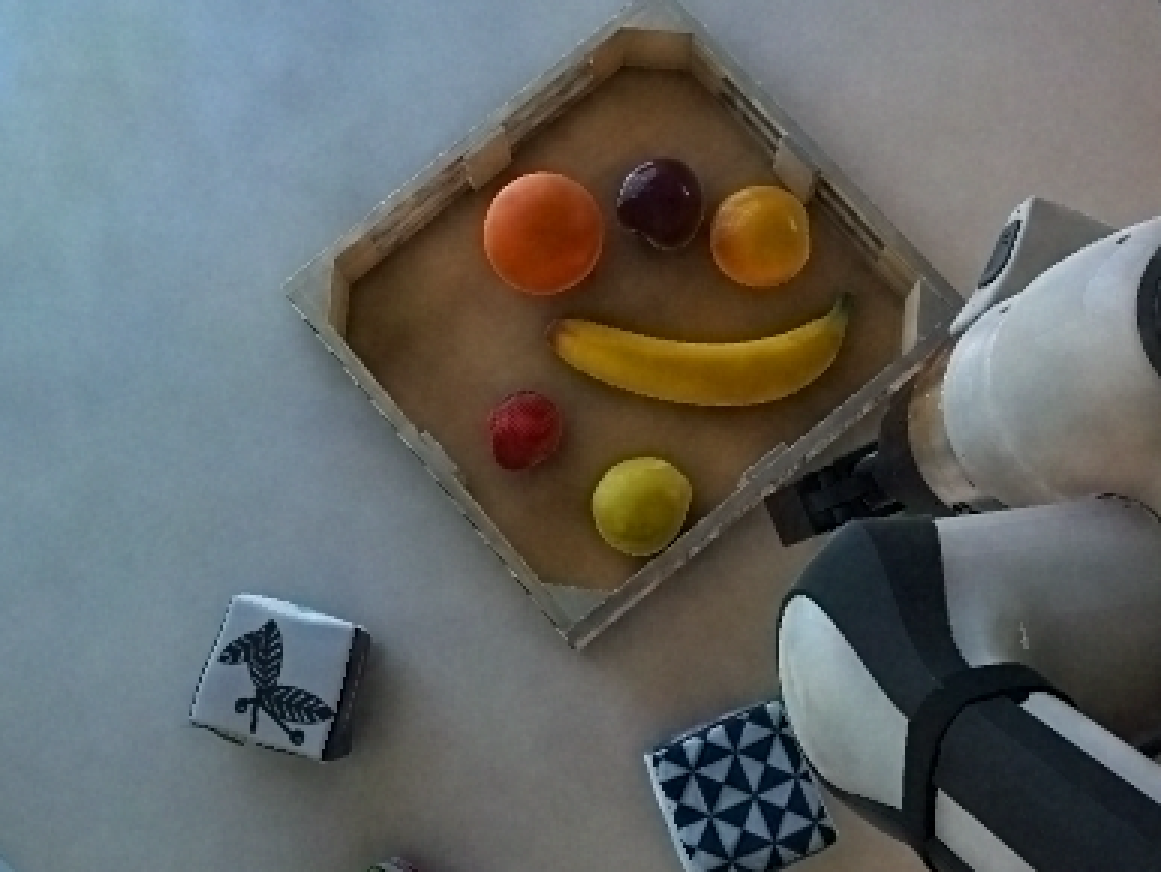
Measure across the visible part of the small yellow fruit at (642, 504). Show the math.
Actual size ≈ 5.8 cm
Edges: (606, 541), (676, 470)
Apparent size = √((676 − 606)² + (541 − 470)²) = 100 px
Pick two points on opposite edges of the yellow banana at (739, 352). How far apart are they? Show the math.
Actual size ≈ 15.4 cm
Edges: (581, 369), (841, 342)
Apparent size = √((841 − 581)² + (369 − 342)²) = 261 px
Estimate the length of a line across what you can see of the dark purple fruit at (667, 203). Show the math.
Actual size ≈ 5.3 cm
Edges: (623, 181), (700, 220)
Apparent size = √((700 − 623)² + (220 − 181)²) = 86 px
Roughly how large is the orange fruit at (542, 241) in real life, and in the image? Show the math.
Actual size ≈ 7.0 cm
Edges: (542, 175), (542, 294)
Apparent size = 294 − 175 = 119 px
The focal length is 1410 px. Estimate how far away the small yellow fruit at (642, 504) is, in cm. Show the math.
Depth = focal length × actual size / apparent size = 1410 × 5.8 / 100 = 81.8 cm
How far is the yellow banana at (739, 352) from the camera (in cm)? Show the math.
Depth = focal length × actual size / apparent size = 1410 × 15.4 / 261 = 83.2 cm
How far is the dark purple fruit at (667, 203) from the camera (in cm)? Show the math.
Depth = focal length × actual size / apparent size = 1410 × 5.3 / 86 = 86.9 cm
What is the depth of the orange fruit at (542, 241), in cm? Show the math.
Depth = focal length × actual size / apparent size = 1410 × 7.0 / 119 = 82.9 cm
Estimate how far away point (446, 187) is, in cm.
87.8
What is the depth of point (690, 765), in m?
0.75
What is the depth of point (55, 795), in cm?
87.0
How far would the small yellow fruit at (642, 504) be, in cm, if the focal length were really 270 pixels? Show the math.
Depth = focal length × actual size / apparent size = 270 × 5.8 / 100 = 15.7 cm
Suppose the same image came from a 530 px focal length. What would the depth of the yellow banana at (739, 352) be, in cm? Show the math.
Depth = focal length × actual size / apparent size = 530 × 15.4 / 261 = 31.3 cm
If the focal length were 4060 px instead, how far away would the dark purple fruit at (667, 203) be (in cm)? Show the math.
Depth = focal length × actual size / apparent size = 4060 × 5.3 / 86 = 250.2 cm
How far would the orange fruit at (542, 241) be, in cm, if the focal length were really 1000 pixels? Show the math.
Depth = focal length × actual size / apparent size = 1000 × 7.0 / 119 = 58.8 cm
